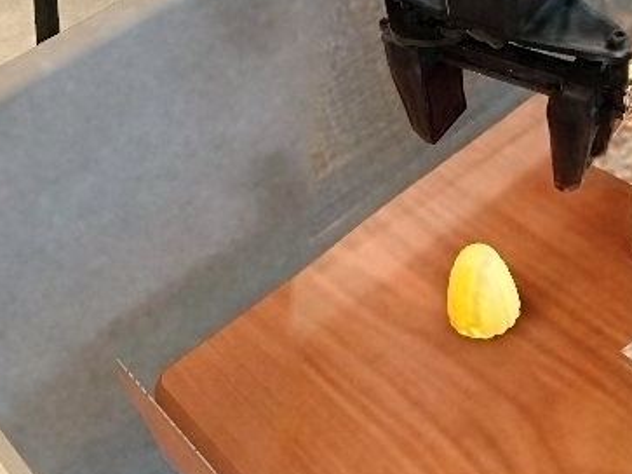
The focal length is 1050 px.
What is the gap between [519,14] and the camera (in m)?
0.336

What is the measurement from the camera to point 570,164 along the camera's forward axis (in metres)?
0.365

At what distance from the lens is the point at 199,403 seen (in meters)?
0.447

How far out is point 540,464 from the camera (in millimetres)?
395

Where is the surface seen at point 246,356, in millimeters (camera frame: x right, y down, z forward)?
(-30, 52, 459)

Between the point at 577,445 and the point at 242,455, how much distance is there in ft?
0.433

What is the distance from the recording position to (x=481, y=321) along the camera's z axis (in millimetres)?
432

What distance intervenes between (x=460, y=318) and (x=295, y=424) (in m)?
0.081

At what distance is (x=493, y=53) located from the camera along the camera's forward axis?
0.364m

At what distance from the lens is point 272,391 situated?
444mm

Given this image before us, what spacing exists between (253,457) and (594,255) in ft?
0.563

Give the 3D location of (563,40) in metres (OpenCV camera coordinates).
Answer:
(0.080, -0.063, 0.333)

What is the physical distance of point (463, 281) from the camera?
0.424 meters

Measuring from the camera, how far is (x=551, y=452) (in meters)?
0.397

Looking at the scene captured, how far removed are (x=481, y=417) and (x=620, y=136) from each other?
17.2 centimetres

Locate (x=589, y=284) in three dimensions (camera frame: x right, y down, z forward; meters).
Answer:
(0.118, 0.021, 0.447)
